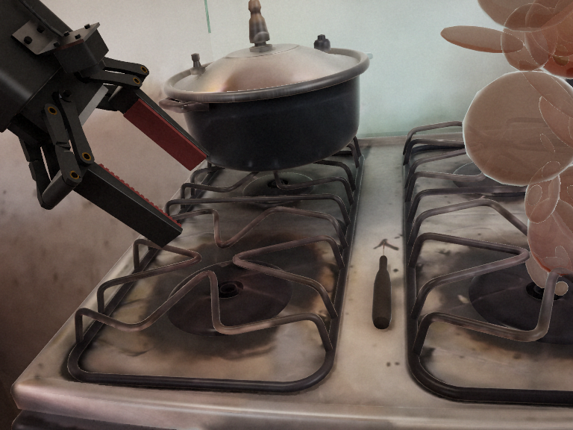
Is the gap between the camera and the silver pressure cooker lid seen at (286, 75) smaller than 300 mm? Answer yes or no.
No.
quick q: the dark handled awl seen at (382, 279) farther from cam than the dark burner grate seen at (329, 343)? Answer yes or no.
Yes.
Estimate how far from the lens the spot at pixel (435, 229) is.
536 mm.
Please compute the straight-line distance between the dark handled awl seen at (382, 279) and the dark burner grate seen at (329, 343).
87 mm.
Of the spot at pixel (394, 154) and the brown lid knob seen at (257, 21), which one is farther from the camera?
The spot at pixel (394, 154).
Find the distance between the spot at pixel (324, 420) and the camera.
330 mm.
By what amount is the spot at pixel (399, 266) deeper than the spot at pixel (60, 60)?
150 mm.
